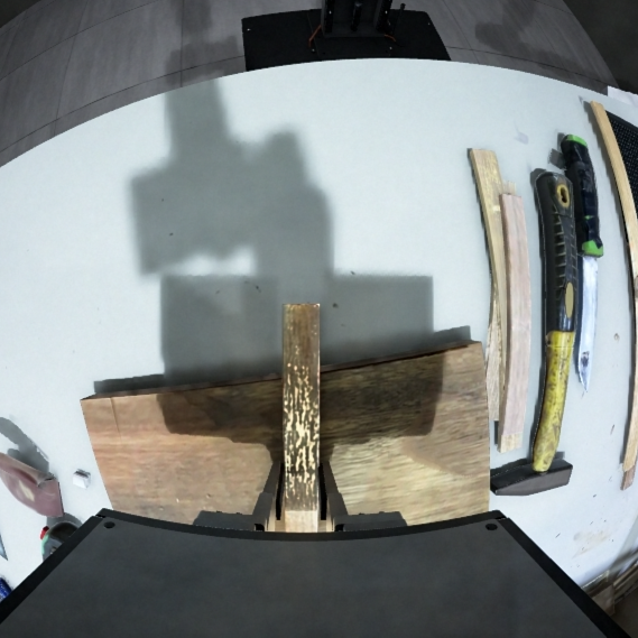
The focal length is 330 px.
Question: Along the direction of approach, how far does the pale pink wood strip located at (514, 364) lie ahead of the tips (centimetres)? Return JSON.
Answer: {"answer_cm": 1.4}

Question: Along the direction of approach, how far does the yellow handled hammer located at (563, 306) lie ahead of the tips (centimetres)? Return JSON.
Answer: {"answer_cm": 0.9}

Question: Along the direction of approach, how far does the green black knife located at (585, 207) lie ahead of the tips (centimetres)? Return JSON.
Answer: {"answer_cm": 1.2}

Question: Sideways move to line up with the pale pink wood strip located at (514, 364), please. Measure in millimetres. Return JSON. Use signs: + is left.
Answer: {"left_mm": -150}

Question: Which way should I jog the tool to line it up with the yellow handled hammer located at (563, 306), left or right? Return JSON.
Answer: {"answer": "right"}

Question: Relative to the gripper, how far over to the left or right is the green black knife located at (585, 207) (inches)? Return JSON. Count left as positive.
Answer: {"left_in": -9.4}

